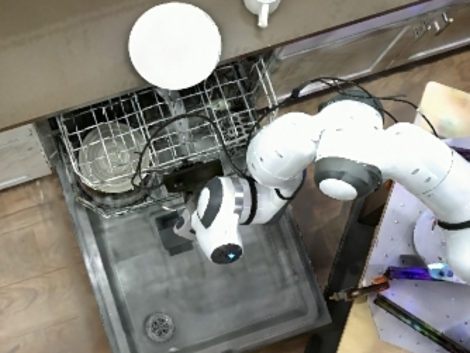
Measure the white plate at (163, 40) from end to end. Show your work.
Physical size ~ 20.1 cm
Edges: (142, 14), (205, 78)
Apparent size = sqrt((205 - 142)**2 + (78 - 14)**2) = 90 px
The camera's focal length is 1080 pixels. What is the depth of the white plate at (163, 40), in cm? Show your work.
Distance from the camera = focal length * physical size / apparent size = 1080 * 20.1 / 90 = 241.2 cm
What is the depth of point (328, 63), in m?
2.924
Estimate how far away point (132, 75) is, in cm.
243.1
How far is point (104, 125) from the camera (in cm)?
291.8
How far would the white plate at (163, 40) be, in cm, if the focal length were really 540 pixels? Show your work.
Distance from the camera = focal length * physical size / apparent size = 540 * 20.1 / 90 = 120.6 cm
